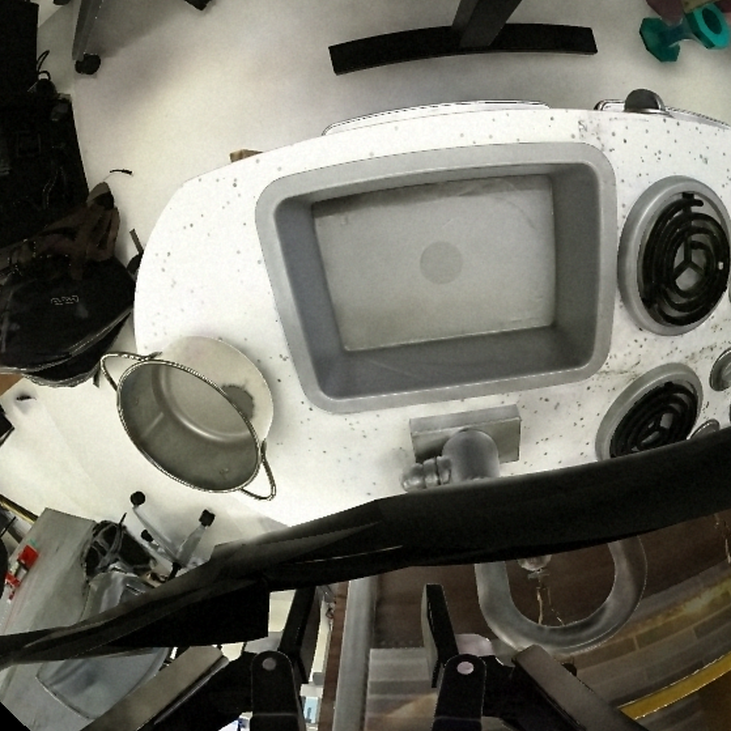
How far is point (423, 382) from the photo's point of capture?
0.28 metres

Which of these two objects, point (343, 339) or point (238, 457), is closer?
point (238, 457)

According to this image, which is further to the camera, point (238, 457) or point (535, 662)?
point (238, 457)

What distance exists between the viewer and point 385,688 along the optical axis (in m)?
0.20

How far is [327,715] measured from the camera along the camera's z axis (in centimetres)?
20.2

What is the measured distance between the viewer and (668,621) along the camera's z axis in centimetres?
16.8

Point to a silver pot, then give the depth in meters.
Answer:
(209, 440), 0.324 meters

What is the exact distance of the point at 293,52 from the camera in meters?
0.56

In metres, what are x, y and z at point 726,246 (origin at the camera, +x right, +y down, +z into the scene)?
(0.288, -0.090, 0.170)

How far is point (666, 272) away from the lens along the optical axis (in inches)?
7.68

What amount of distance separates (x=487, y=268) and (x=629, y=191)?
0.458ft

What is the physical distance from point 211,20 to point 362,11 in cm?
36.9

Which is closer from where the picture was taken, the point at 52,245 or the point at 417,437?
the point at 417,437

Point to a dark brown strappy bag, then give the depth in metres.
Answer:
[100,229], 0.690 metres

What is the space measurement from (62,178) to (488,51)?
3.769 feet

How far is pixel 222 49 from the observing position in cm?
55.2

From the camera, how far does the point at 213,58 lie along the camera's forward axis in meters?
0.56

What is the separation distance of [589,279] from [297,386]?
0.25 m

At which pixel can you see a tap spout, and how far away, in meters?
(627,598), 0.125 meters

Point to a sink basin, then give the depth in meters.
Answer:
(440,309), 0.314 meters

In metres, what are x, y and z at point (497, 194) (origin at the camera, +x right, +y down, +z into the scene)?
(0.108, -0.140, 0.258)
